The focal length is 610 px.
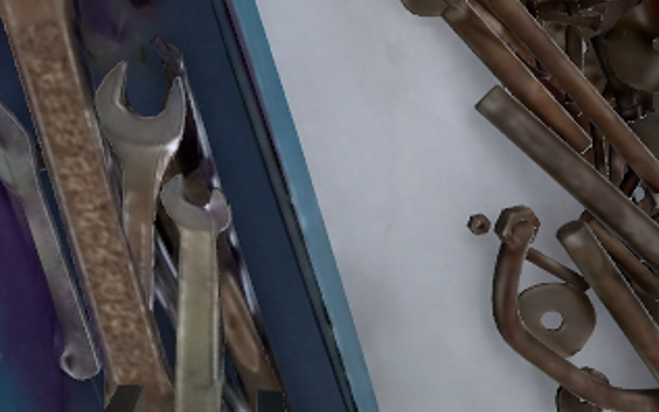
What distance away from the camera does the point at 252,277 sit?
223 mm

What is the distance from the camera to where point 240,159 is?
0.712ft

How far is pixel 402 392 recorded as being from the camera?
0.23 metres

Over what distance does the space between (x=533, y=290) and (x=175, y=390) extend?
12.8 cm

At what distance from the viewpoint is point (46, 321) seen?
21.2cm

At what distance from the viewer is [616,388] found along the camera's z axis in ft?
0.75

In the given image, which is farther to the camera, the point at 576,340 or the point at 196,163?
the point at 576,340

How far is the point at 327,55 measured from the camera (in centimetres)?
21.6

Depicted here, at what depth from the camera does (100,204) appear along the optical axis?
19.3 cm

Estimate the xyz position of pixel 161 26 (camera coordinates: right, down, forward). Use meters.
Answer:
(-0.060, -0.063, 0.209)

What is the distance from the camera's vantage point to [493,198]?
0.23 meters

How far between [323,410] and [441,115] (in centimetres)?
11.5

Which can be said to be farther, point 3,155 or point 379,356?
point 379,356

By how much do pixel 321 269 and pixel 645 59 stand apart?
11.6 cm

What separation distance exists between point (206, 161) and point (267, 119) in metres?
0.06

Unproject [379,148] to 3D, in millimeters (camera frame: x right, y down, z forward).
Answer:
(16, -20, 221)

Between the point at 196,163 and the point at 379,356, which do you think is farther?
the point at 379,356
